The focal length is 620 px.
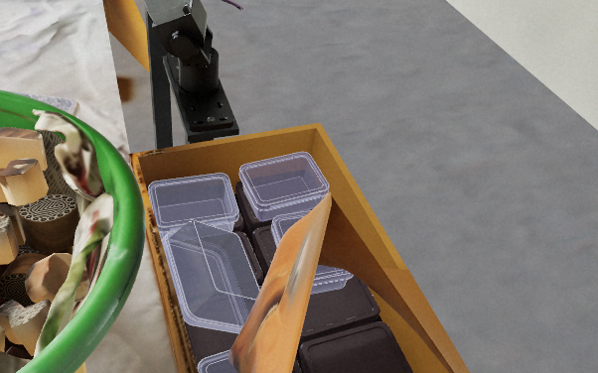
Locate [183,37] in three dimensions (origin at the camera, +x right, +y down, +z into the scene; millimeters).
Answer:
(-165, -213, 882)

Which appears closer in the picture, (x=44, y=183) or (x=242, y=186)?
(x=44, y=183)

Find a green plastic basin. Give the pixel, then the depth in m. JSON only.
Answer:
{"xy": [83, 338], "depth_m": 0.442}

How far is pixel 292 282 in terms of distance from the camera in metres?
0.534

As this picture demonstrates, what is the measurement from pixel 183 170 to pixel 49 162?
0.307 m

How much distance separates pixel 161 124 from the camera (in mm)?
1600

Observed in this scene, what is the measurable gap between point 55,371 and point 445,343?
17.16 inches

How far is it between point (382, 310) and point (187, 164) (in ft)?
1.165

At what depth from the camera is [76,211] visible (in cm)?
58.3

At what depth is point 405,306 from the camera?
552 mm

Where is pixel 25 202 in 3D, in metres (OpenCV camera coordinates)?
(-0.259, 0.016, 0.586)

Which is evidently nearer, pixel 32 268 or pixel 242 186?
pixel 32 268

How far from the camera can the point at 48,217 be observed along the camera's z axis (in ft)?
1.858

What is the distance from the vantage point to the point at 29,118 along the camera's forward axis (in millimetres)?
627

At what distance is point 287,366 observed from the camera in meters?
0.445

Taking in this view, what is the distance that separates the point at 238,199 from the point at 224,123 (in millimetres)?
126

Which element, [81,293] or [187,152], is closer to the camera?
[81,293]

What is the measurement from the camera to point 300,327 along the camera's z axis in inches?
18.18
